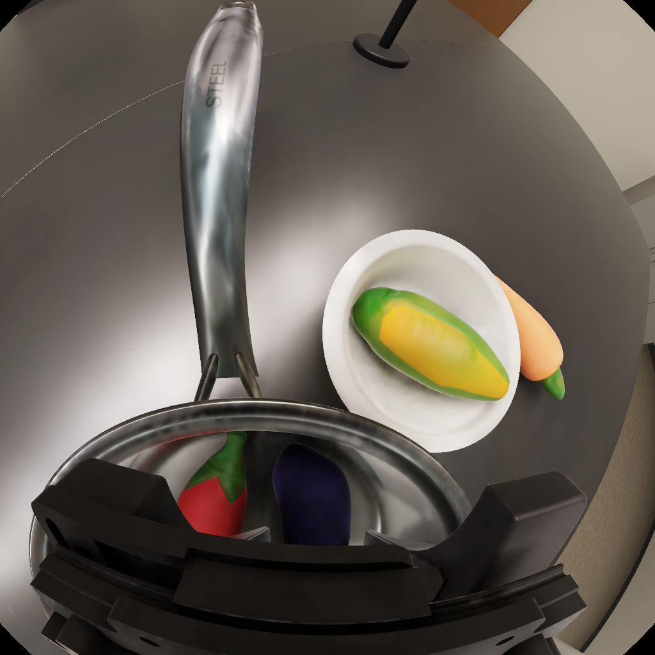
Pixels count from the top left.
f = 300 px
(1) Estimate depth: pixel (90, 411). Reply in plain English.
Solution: From where the picture was taken, pixel (90, 411) is about 13.0 cm away.
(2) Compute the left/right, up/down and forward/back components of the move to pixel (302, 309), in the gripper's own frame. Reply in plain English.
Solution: The TCP reaches pixel (302, 309) after a tool-frame translation of 0.8 cm left, 10.4 cm up and 6.8 cm forward.
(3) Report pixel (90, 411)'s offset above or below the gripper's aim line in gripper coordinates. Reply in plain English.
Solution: For the arm to point straight at pixel (90, 411), its up/down shift in gripper coordinates is 5.6 cm up.
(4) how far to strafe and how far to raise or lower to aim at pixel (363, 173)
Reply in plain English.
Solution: The gripper is lined up with pixel (363, 173) once it moves 3.3 cm right and 20.0 cm up.
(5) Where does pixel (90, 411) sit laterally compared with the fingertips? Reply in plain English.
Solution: For the fingers to line up with pixel (90, 411), the hand should shift 12.8 cm left.
